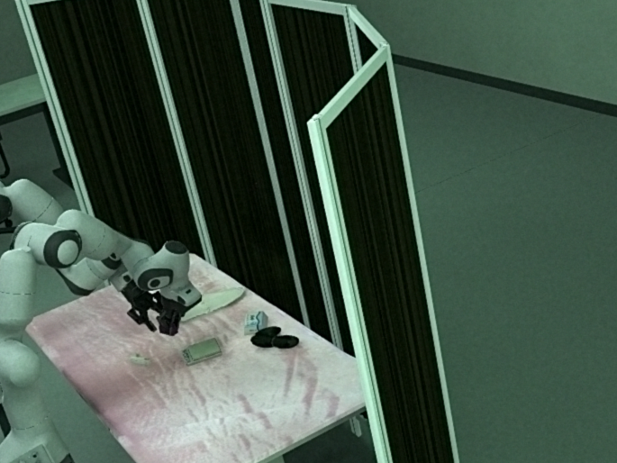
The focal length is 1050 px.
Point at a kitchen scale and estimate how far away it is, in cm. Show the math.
Location: (194, 349)
Endpoints: (184, 357), (218, 346)
Size in pixels = sqrt((218 - 184)^2 + (357 - 346)^2) = 36 px
Actual size ≈ 11.5 cm
Depth = focal length * actual size / size in pixels = 1050 * 11.5 / 36 = 335.4 cm
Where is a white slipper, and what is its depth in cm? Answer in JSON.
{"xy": [232, 295], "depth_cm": 370.7}
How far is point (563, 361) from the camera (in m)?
4.304
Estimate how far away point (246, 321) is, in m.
3.479
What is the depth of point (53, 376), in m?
5.021
